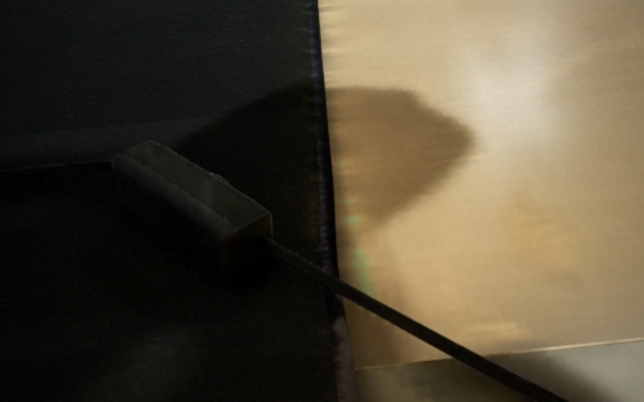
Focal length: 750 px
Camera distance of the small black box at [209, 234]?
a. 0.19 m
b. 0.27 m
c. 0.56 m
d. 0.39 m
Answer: a.
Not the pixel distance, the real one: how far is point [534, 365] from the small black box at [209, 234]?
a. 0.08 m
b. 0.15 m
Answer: a.
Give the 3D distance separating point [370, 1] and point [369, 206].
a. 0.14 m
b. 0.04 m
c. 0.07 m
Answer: a.
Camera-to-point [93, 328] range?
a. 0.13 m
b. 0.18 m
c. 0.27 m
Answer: b.
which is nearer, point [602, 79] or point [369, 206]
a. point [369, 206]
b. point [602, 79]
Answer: a.
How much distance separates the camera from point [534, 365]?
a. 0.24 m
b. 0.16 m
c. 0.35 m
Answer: b.
